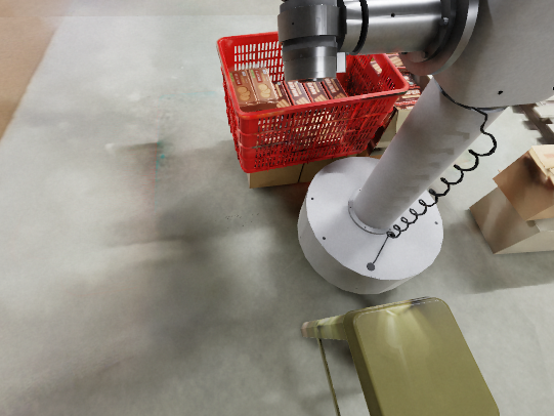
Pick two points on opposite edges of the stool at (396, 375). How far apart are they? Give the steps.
Physical span ≈ 41.5 cm
Edges: (329, 392), (473, 356)
Span in pixels = √((473 - 329)² + (392 - 356)²) = 148 px
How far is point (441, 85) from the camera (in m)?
0.601
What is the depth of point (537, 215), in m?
1.139
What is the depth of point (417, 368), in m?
0.717
